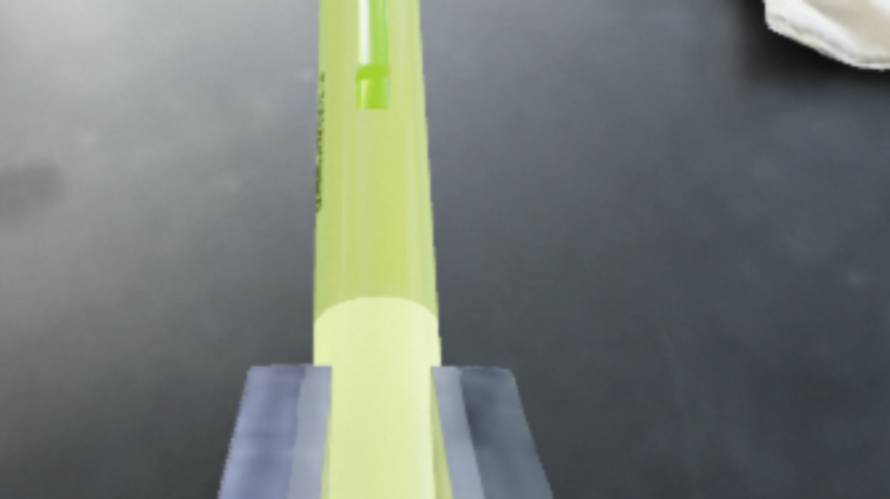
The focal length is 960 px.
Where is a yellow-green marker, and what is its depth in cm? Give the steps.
Pixel: (370, 75)
Opposite edges: (316, 231), (432, 230)
Span in pixels = sqrt((432 - 316)**2 + (231 - 230)**2) = 116 px
Real span ~ 1.2 cm
Distance from the camera = focal length * real span / span in pixels = 960 * 1.2 / 116 = 9.9 cm
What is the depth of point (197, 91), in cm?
26.3
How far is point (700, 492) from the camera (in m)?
0.21
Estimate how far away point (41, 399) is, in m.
0.22
